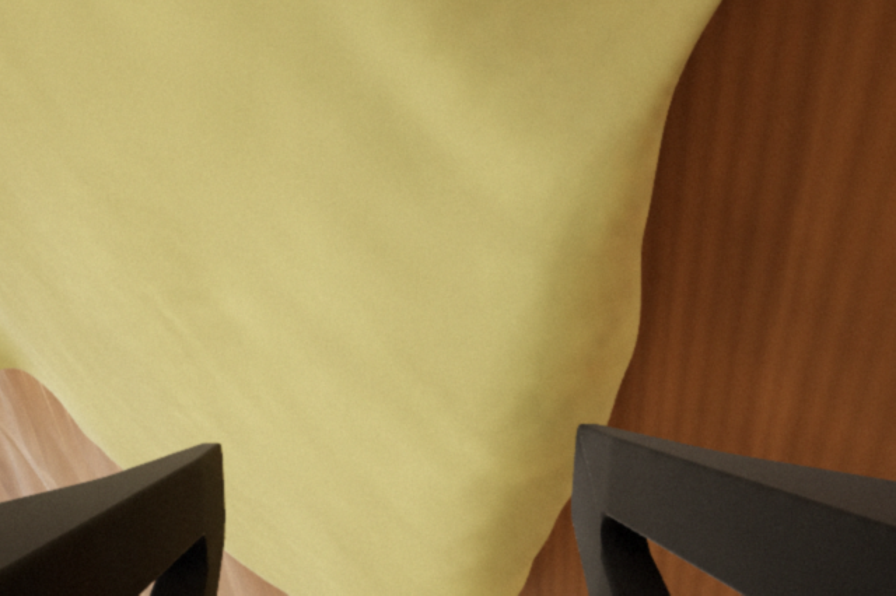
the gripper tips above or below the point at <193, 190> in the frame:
below
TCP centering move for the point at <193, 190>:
0.03 metres to the left, then 0.03 metres up
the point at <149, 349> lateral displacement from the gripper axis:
0.05 metres to the left
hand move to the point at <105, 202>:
0.05 metres to the left, then 0.03 metres up, then 0.05 metres forward
